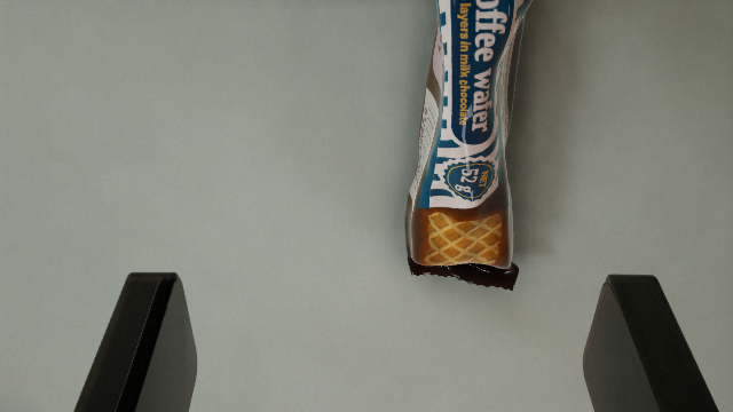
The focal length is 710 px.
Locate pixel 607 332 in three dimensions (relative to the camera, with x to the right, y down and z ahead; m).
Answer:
(0.034, 0.018, 0.101)

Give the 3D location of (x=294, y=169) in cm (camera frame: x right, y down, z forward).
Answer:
(-2.2, -1.1, 21.5)

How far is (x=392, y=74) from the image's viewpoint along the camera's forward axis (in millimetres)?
195

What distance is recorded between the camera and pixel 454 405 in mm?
281

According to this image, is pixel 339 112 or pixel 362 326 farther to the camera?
pixel 362 326

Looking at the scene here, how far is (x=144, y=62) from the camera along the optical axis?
0.636 ft

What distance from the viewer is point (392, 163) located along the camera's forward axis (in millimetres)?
213

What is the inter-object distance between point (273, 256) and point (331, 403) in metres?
0.078

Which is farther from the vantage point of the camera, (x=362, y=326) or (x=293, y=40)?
(x=362, y=326)

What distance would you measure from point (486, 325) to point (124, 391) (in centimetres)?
18.6

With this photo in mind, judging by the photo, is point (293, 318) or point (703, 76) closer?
point (703, 76)

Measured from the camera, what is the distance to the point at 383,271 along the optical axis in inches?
9.41

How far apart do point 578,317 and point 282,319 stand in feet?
0.343

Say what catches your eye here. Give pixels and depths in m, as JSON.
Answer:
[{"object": "snack packet", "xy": [467, 70], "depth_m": 0.159}]

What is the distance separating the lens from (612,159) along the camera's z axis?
0.211 meters

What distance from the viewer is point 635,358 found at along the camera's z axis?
0.298 feet

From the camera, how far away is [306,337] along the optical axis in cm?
25.8

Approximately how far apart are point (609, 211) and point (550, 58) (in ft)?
0.190
